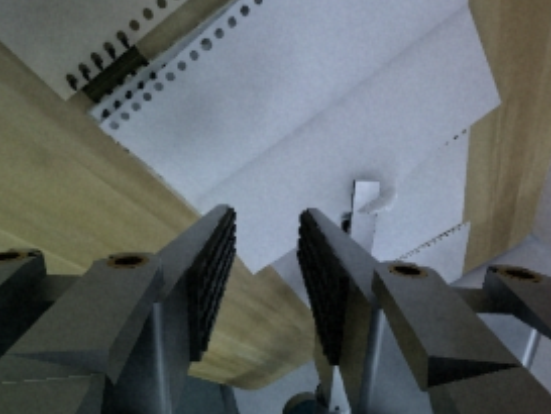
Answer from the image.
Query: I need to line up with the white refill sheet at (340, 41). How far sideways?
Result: Best guess: 50 mm to the right.
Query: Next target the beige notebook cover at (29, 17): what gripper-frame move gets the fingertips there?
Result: Travel 119 mm to the left, 96 mm up and 71 mm forward.
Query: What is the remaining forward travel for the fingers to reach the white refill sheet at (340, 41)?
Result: It's 125 mm.
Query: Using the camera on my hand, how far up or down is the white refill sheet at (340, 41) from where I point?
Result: Just 101 mm up.
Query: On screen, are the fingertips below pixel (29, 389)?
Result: No.
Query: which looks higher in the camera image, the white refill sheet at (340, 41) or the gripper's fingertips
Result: The white refill sheet at (340, 41) is higher in the camera image.
